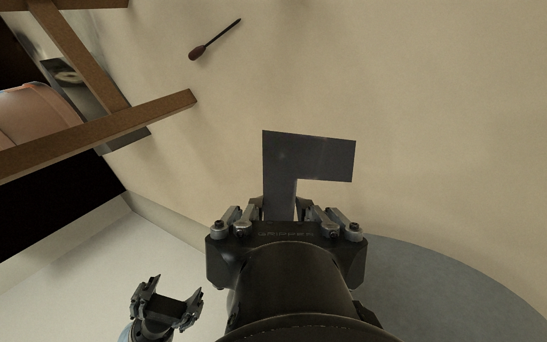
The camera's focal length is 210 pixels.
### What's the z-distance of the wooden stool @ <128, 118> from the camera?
40.9 cm from the camera.

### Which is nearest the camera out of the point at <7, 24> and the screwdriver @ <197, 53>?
The screwdriver @ <197, 53>, I think.

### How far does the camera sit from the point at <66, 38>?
Roughly 37.6 cm from the viewpoint.

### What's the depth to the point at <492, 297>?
Roughly 24.4 cm from the viewpoint.

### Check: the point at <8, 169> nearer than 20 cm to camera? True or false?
false

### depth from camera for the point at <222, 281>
Roughly 10.9 cm.

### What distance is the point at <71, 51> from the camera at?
I'd estimate 37.7 cm.

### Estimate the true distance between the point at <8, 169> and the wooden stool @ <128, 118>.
17.7 cm

